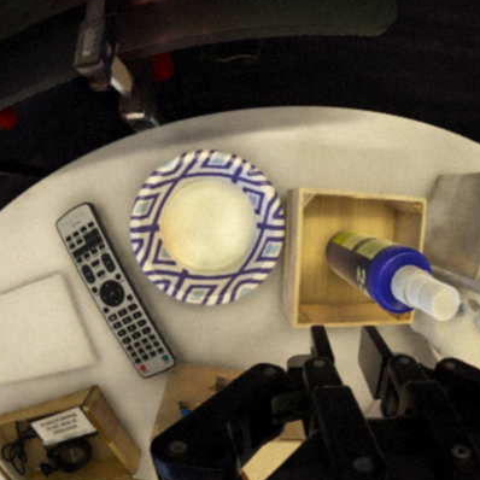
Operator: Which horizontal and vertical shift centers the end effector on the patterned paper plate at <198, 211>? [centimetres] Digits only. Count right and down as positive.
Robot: (-11.5, -5.4)
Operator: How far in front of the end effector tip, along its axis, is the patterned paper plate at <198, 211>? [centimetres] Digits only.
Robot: 18.9
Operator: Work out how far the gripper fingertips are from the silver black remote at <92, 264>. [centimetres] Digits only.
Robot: 27.4
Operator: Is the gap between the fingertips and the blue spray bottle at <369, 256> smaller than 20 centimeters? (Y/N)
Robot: Y
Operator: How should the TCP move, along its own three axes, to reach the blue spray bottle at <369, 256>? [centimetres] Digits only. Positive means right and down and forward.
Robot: (3.9, -2.5, 9.6)
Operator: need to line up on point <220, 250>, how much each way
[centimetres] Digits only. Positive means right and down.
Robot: (-9.3, -1.2)
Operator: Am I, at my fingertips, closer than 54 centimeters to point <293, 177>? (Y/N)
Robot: Y
